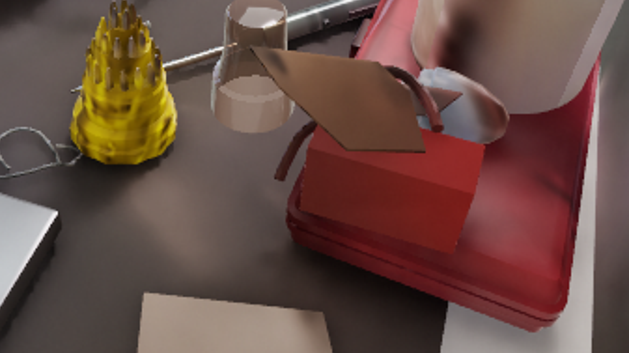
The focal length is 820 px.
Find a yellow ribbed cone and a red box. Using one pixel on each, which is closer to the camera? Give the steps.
Yellow ribbed cone: pixel (116, 88), depth ~ 39.6 cm
Red box: pixel (420, 167), depth ~ 32.9 cm
Depths: 32.9 < 39.6
Closer to the camera: red box
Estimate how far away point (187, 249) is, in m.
0.39
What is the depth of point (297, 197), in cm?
37.6
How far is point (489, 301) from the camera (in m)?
0.36
